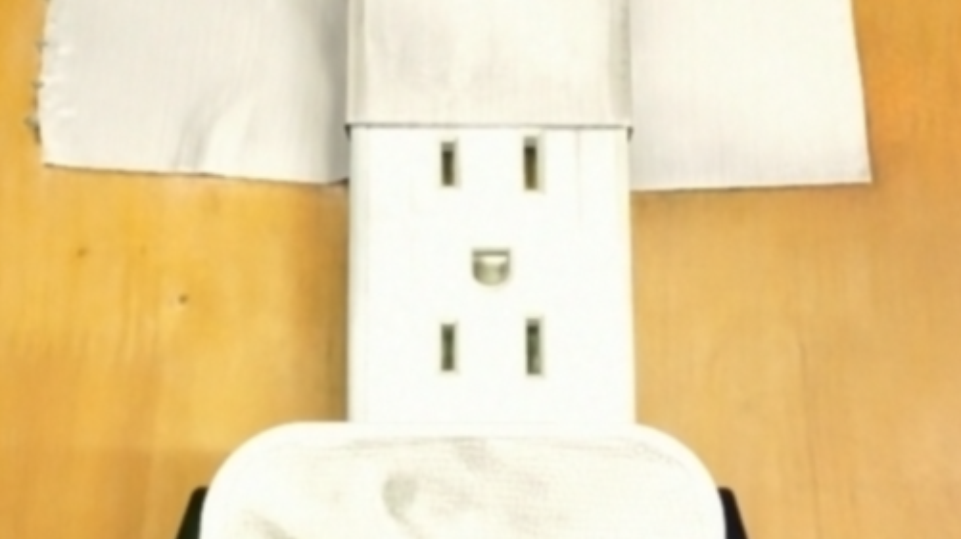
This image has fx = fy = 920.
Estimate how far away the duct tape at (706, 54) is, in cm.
17.1
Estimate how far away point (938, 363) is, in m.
0.163
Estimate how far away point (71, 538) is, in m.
0.159
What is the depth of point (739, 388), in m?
0.163
